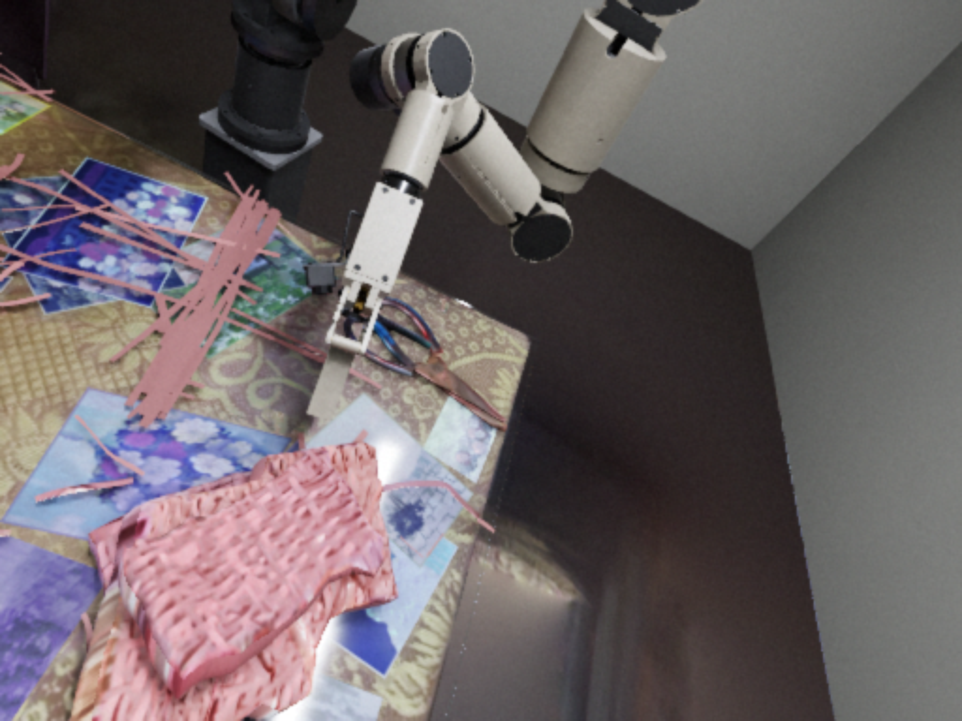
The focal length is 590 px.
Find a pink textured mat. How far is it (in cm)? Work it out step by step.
Position in the image: (185, 573)
Endpoints: (220, 510), (282, 630)
Size in pixels = √((282 - 220)² + (630 - 510)²) = 135 px
True size ≈ 9.9 cm
Depth = focal length × true size / size in pixels = 590 × 9.9 / 135 = 43.3 cm
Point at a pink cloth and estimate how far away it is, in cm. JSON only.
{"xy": [96, 543], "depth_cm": 43.0}
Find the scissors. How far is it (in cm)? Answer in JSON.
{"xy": [446, 376], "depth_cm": 67.3}
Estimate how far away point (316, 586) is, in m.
0.446
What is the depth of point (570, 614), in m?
1.407
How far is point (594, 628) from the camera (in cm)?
141.2
